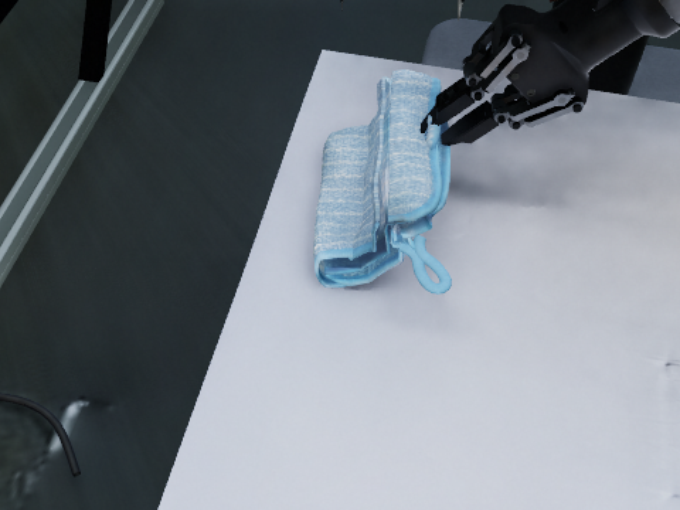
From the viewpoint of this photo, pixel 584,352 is 63 centimetres away.
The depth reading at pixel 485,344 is 63 centimetres.
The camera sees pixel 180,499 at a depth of 56 centimetres.
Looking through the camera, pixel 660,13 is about 54 centimetres away.
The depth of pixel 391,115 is 66 centimetres.
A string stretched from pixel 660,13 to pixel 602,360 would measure 25 centimetres.
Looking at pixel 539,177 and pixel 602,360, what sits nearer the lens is pixel 602,360.
